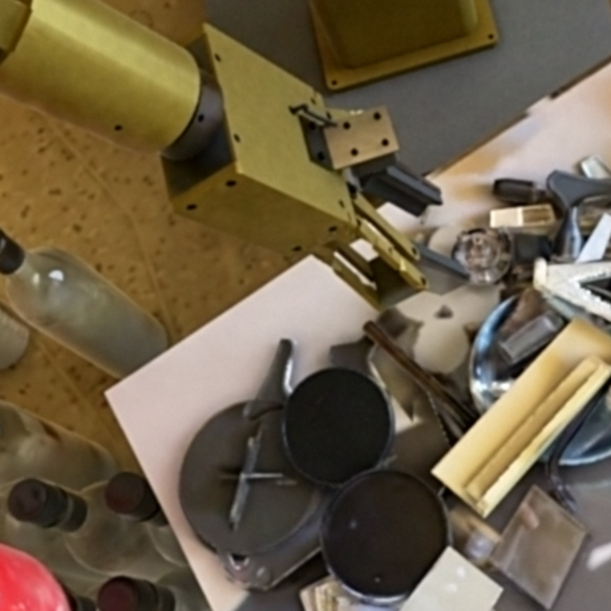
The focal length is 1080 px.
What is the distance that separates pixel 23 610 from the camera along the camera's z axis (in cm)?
68.0

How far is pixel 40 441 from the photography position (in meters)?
1.00

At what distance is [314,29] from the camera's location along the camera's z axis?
1234mm

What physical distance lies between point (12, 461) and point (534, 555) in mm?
510

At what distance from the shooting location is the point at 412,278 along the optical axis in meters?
0.58

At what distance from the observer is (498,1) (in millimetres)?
1181

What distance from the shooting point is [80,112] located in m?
0.43

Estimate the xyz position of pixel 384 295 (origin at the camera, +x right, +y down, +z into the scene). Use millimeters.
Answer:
(44, -6, 592)

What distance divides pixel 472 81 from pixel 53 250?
480 millimetres

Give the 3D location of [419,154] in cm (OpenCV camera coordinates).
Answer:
(12.2, -16.2, 114.6)

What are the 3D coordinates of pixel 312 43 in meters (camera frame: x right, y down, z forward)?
(0.009, -0.301, 1.228)

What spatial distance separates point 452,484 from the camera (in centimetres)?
63.9

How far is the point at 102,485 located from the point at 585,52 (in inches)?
26.14

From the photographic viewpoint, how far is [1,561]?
0.69 meters

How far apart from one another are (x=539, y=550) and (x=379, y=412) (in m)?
0.12

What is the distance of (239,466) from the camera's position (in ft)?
2.31
